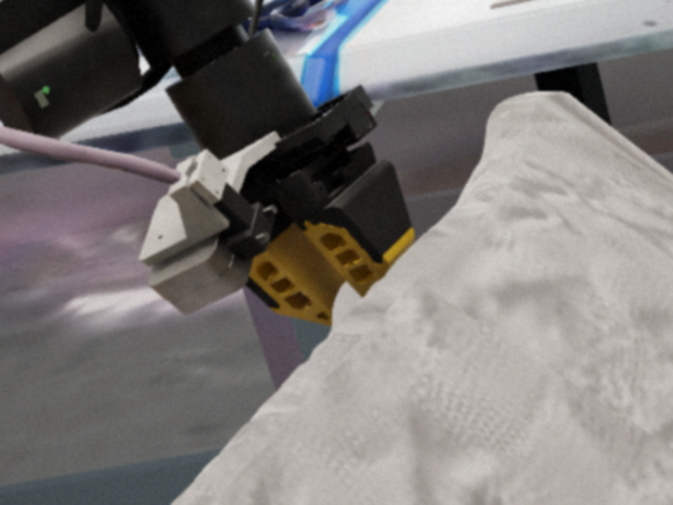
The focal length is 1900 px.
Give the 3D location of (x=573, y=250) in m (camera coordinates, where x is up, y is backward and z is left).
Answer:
(0.001, -0.939, -0.117)

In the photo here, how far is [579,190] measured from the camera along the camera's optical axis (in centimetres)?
102.5

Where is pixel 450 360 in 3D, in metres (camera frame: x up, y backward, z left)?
(-0.049, -0.864, -0.052)

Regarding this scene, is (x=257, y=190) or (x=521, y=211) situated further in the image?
(x=521, y=211)

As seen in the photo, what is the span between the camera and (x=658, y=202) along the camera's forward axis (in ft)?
3.588

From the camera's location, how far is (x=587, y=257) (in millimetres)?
941

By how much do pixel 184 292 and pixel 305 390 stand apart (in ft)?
0.228

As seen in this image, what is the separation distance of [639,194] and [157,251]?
13.85 inches

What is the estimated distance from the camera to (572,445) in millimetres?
871

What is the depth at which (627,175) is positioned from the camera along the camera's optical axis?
1.101 m

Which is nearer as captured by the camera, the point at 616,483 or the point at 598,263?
the point at 616,483

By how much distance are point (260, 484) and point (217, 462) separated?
0.023m

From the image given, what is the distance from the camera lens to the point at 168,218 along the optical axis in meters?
0.857

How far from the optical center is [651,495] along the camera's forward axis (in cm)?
87.6

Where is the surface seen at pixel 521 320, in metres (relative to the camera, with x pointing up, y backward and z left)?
(-0.032, -0.886, -0.086)

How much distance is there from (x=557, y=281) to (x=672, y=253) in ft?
0.466

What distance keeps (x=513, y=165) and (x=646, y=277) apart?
93mm

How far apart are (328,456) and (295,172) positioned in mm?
131

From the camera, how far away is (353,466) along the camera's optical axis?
84.4cm

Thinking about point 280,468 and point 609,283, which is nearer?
point 280,468

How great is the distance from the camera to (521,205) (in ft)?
3.100
